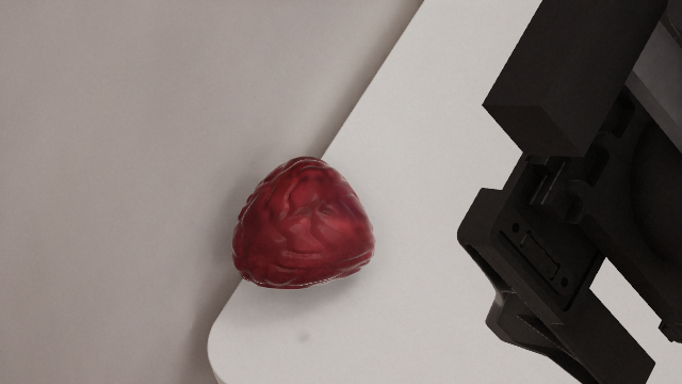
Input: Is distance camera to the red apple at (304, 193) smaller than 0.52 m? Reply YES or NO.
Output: NO
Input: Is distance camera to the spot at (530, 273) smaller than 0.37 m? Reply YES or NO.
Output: NO
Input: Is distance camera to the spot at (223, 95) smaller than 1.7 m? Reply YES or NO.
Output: YES
